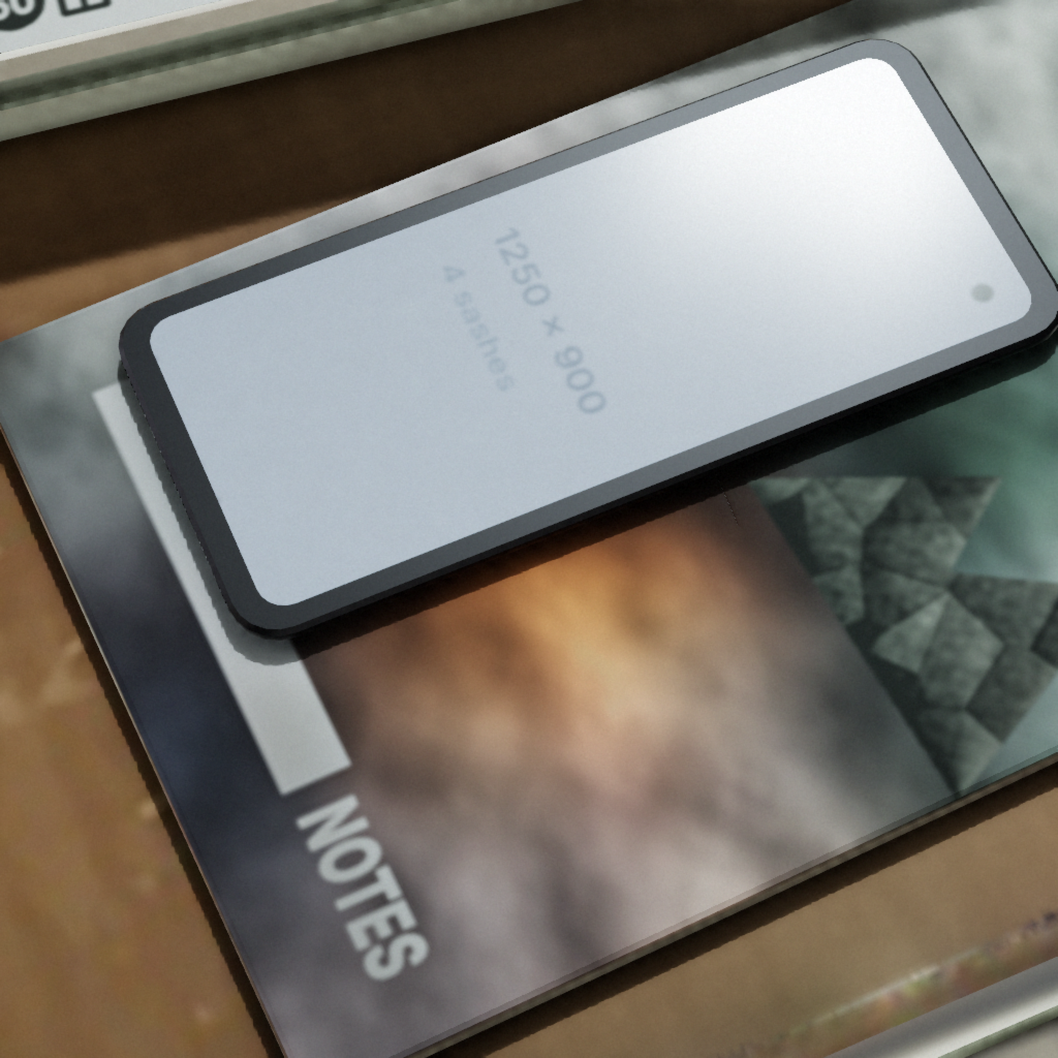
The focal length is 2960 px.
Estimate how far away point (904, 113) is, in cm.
63.2
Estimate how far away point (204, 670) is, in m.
0.58
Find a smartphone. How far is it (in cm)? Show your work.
Position in the image: (463, 436)
Opposite edges: (176, 488), (986, 169)
Size in pixels = sqrt((986 - 176)**2 + (488 - 169)**2) = 871 px
True size ~ 18.3 cm
Distance = focal length * true size / size in pixels = 2960 * 18.3 / 871 = 62.2 cm
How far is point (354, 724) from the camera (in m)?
0.57
